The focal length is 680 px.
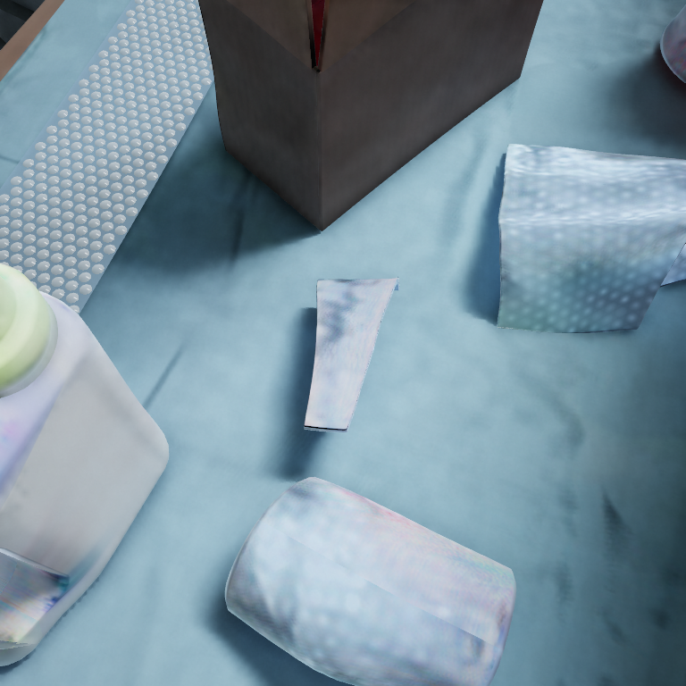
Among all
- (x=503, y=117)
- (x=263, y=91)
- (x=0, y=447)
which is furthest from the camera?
(x=503, y=117)

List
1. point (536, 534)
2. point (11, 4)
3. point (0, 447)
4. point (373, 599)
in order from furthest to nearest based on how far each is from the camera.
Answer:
1. point (11, 4)
2. point (536, 534)
3. point (373, 599)
4. point (0, 447)

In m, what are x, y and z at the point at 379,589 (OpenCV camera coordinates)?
(0.015, 0.105, 0.287)

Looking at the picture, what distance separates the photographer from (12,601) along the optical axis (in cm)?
32.9

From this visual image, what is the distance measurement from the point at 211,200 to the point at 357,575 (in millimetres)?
291

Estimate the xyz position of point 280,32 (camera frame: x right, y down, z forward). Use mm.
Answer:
(-32, -159, 345)

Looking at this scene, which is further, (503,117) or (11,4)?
(11,4)

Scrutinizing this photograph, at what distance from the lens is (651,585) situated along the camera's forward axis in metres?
0.355

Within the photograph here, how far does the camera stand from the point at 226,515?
1.228 ft

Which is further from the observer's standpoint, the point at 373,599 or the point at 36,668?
the point at 36,668

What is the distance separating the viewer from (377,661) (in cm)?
28.0

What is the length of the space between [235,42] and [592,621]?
37.1 cm

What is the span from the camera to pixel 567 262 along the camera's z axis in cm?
39.2

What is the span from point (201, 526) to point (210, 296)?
148 millimetres

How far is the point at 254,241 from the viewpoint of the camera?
1.510 ft

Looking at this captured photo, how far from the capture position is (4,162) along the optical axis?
0.496 m

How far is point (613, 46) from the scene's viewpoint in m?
0.545

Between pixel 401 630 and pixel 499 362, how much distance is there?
0.188m

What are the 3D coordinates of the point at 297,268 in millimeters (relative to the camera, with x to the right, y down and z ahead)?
(-30, -50, 450)

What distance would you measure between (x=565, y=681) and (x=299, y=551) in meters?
0.152

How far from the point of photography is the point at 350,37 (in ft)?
1.113

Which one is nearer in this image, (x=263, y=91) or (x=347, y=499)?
(x=347, y=499)

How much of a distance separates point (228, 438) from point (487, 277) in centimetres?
19.6
